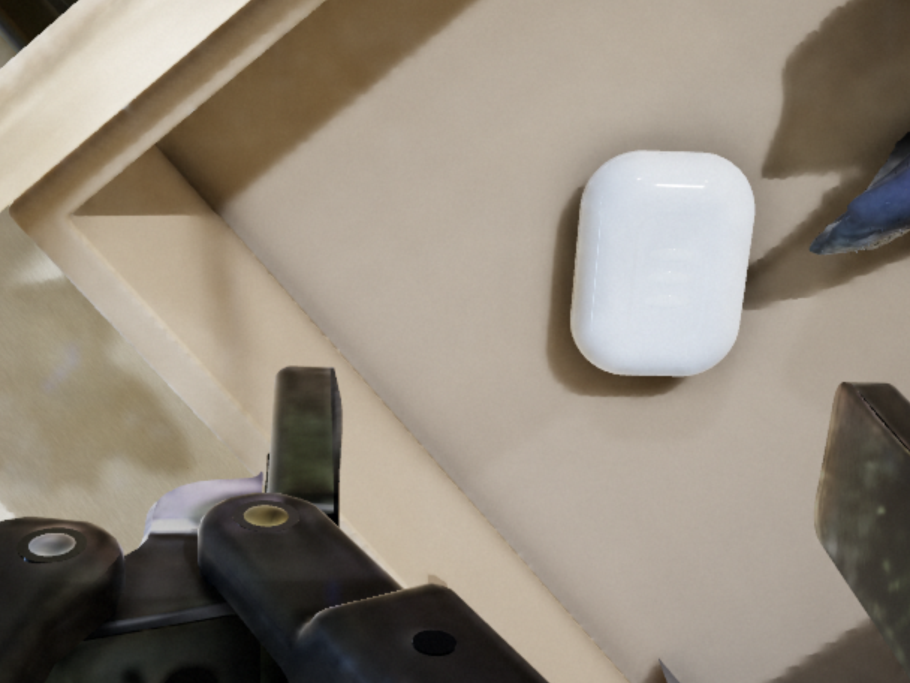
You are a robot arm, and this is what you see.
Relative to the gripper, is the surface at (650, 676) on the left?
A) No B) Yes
A
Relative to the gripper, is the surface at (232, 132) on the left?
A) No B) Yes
B
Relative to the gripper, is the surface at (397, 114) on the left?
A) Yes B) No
A
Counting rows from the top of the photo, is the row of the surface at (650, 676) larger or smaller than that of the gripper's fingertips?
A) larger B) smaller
A
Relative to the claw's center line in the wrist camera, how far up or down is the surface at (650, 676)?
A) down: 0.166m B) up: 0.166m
A
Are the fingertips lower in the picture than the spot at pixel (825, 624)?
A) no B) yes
A
